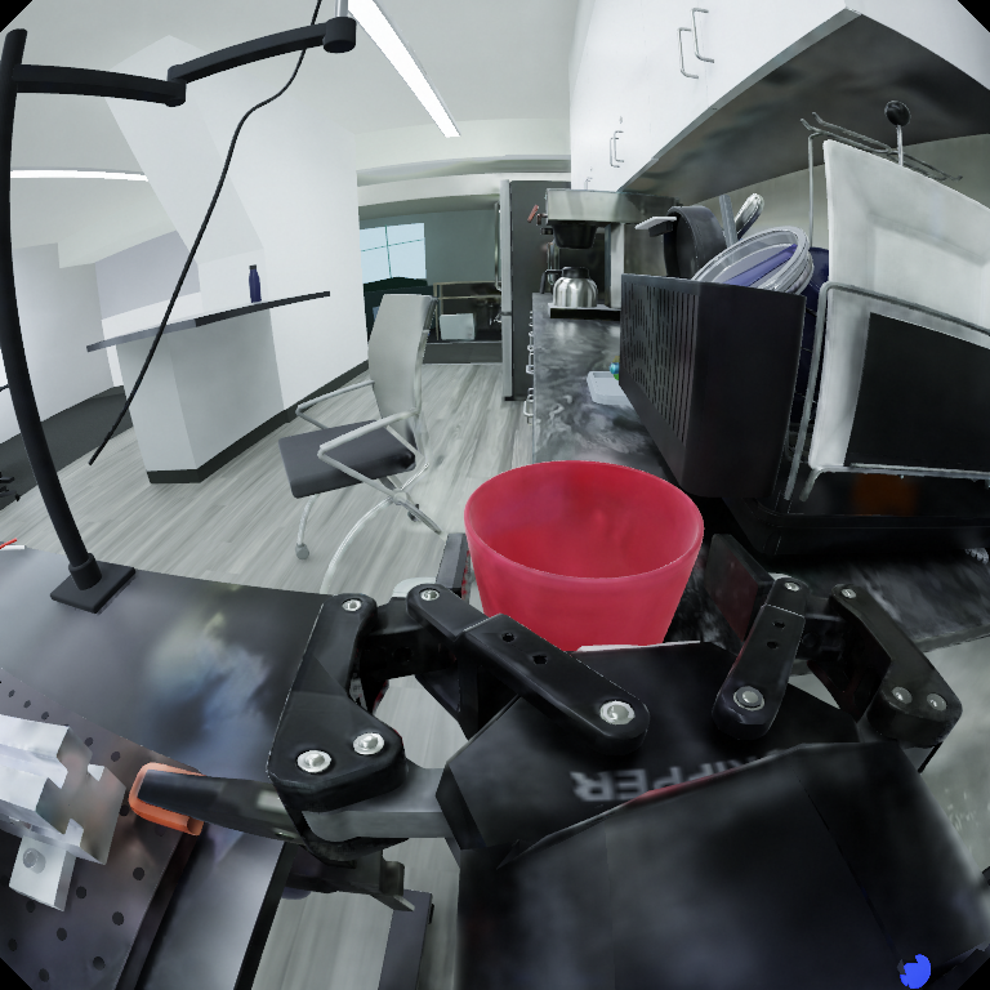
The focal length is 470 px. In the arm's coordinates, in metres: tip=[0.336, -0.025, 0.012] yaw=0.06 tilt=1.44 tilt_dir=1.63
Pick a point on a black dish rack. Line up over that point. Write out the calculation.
Black dish rack: at (914, 486)
Spot straight below the gripper: (575, 651)
Error right in the image ≈ 0.352 m
Error up in the image ≈ 0.143 m
Image right, in the arm's axes = (cos(yaw), sin(yaw)) = (cos(0.06), sin(0.06)) = (0.998, 0.060)
Image up, in the arm's axes = (-sin(yaw), cos(yaw)) = (-0.060, 0.998)
Move = error right × image right + error up × image up = 0.352 × (0.998, 0.060) + 0.143 × (-0.060, 0.998) = (0.343, 0.164) m
Target = tip + move = (0.336, -0.025) + (0.343, 0.164) = (0.679, 0.139) m
Length of the move = √(0.343² + 0.164²) = 0.380 m
Lined up already (within 0.02 m)? 0.380 ≥ 0.02, so no
